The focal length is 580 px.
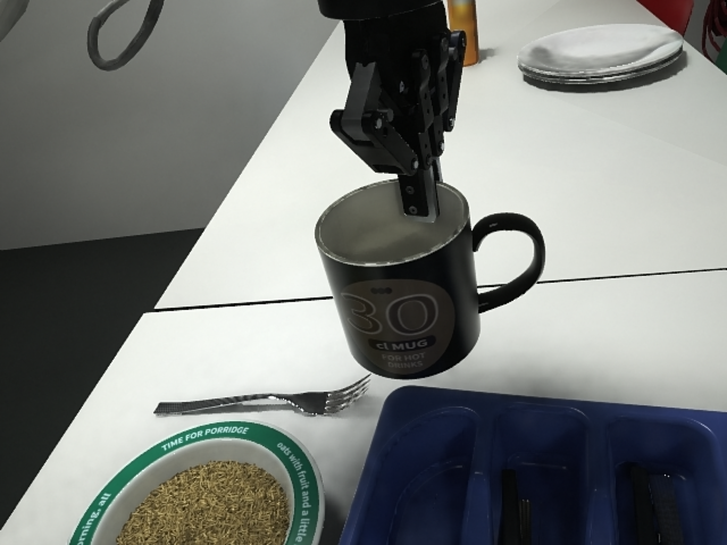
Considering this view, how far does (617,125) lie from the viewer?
81.0cm

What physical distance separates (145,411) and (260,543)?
21.5 cm

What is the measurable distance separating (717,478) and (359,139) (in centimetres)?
27.2

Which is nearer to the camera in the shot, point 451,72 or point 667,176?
point 451,72

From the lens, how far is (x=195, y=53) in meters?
1.991

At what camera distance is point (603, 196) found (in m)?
0.664

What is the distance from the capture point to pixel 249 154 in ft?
7.206

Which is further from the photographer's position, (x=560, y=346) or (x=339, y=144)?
(x=339, y=144)

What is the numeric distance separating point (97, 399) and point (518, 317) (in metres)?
0.399

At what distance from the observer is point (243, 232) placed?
2.476 ft

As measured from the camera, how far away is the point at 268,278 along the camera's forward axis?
2.143ft

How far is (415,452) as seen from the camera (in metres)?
0.396

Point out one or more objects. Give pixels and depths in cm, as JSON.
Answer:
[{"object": "white bowl", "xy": [145, 470], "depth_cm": 39.9}, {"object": "grains", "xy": [192, 486], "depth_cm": 39.9}]

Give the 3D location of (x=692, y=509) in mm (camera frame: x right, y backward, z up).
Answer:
(200, -351, -144)

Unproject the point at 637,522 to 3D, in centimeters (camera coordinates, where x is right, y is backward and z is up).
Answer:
(16.3, -34.3, -14.9)

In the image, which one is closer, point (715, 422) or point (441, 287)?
point (441, 287)

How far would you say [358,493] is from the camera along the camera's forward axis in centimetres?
35.4

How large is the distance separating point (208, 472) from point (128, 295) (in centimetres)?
184.1
